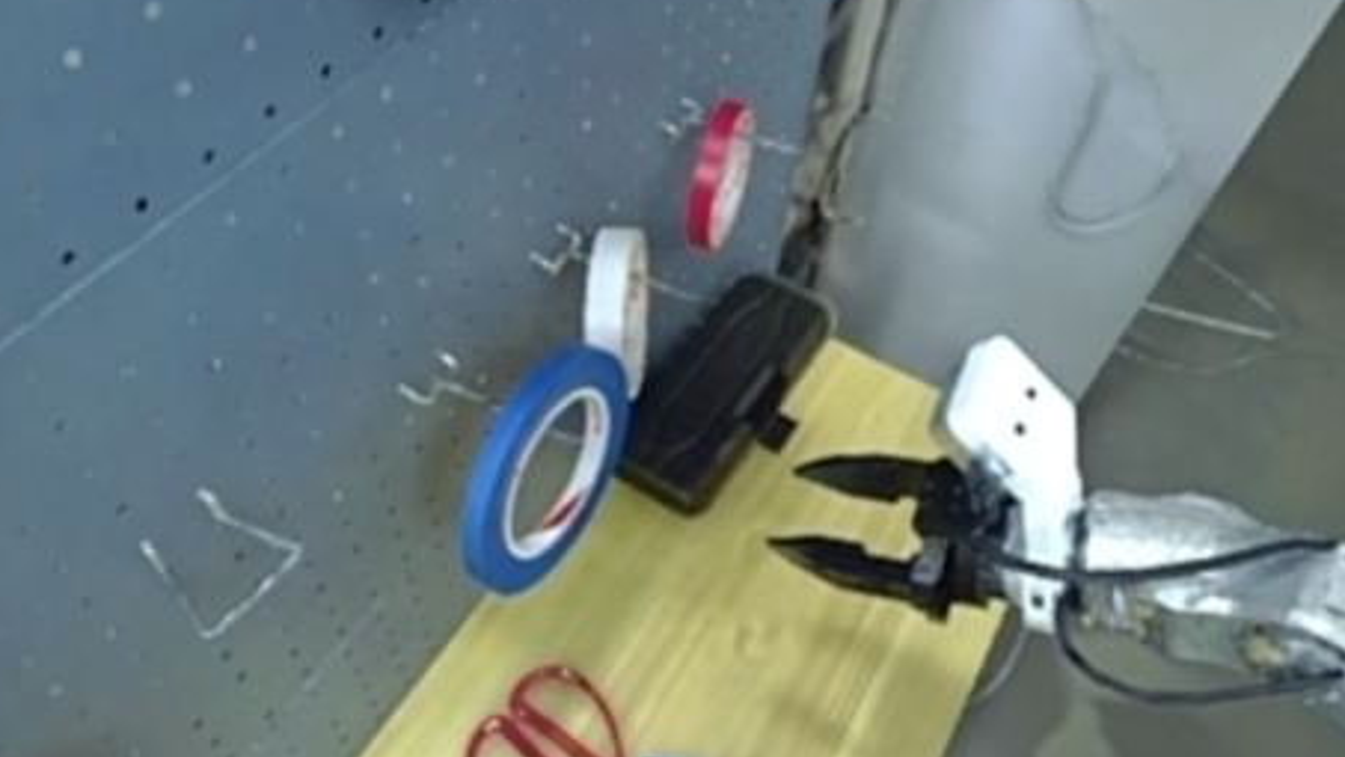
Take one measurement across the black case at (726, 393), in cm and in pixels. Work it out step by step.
Physical size ~ 11.0 cm
Edges: (671, 350), (786, 441)
Size in pixels = sqrt((786 - 671)**2 + (441 - 350)**2) = 147 px
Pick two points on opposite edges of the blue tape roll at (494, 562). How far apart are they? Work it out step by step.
Physical size ~ 11.6 cm
Edges: (485, 587), (603, 350)
Size in pixels = sqrt((603 - 485)**2 + (587 - 350)**2) = 265 px
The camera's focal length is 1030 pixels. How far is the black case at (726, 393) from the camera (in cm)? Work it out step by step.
Distance = focal length * physical size / size in pixels = 1030 * 11.0 / 147 = 77.1 cm
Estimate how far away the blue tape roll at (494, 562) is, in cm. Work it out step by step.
Distance = focal length * physical size / size in pixels = 1030 * 11.6 / 265 = 45.1 cm
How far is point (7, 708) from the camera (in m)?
0.339
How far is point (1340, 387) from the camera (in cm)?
159.1
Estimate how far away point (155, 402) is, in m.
0.335
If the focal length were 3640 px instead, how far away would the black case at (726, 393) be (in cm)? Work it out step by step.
Distance = focal length * physical size / size in pixels = 3640 * 11.0 / 147 = 272.4 cm
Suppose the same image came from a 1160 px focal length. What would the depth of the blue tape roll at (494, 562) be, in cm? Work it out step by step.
Distance = focal length * physical size / size in pixels = 1160 * 11.6 / 265 = 50.8 cm
